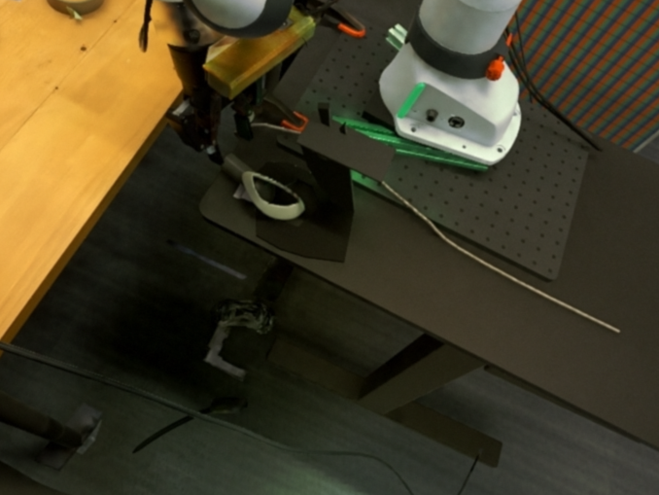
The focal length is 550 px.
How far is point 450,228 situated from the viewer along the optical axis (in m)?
0.790

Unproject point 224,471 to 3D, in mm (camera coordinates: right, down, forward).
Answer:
(-267, 565, 1379)

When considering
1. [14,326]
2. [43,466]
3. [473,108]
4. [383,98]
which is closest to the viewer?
[14,326]

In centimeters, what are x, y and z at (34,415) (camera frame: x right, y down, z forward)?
(-51.4, 29.3, 95.1)

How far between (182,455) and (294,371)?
0.346 meters

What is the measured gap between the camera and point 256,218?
74.1cm

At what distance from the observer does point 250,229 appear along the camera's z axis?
73.8 centimetres

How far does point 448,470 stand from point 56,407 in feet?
3.401

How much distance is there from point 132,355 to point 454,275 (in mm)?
1004

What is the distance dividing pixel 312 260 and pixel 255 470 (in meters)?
0.874

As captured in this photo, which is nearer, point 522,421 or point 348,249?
point 348,249

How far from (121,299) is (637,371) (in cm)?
124.8

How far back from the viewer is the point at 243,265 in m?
1.619

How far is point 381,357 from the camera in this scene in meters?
1.588

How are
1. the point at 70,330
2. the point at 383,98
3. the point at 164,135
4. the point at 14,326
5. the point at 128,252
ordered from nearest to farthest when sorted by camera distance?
the point at 14,326, the point at 383,98, the point at 70,330, the point at 128,252, the point at 164,135

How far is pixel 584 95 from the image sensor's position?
159.0cm

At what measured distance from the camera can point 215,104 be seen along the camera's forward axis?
0.634 m

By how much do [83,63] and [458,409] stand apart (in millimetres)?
1297

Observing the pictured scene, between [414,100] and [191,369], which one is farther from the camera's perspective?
[191,369]

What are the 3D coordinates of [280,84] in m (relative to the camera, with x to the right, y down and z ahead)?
(-0.076, -0.255, 0.851)

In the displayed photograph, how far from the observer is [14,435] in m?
1.318

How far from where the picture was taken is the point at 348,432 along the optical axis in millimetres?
1482

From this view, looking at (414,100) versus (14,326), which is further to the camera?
(414,100)
